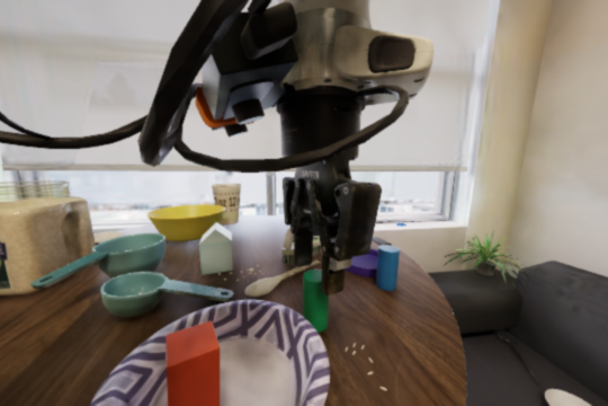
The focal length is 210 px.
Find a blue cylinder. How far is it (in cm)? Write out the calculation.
Pixel: (389, 274)
Edges: (385, 290), (389, 244)
Apparent span = sqrt((389 - 385)^2 + (290 - 244)^2) = 46 px
Physical span ≈ 6.7 cm
Distance = focal length * physical span / apparent span = 210 * 6.7 / 46 = 30.6 cm
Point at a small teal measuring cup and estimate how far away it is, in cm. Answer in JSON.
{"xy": [143, 291], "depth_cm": 28.6}
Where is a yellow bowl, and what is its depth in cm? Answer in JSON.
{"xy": [180, 224], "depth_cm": 47.4}
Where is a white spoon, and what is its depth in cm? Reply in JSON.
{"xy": [270, 284], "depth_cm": 31.2}
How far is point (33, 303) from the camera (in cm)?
27.6
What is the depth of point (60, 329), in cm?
23.3
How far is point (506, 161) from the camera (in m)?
1.323
